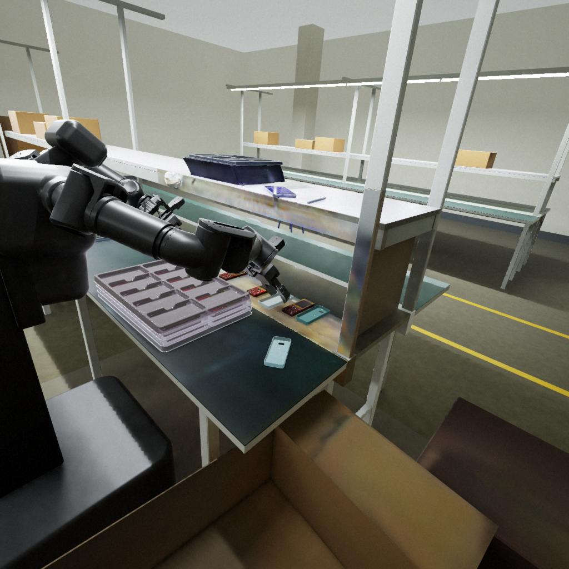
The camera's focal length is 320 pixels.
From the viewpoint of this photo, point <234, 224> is 2.3 m away.
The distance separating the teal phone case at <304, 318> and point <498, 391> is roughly 1.6 m.
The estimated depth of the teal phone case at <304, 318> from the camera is 1.2 m.
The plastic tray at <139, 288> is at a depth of 1.2 m.
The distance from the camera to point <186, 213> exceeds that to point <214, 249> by 1.8 m.
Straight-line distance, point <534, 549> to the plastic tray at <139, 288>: 1.3 m.
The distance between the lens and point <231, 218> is 2.5 m.
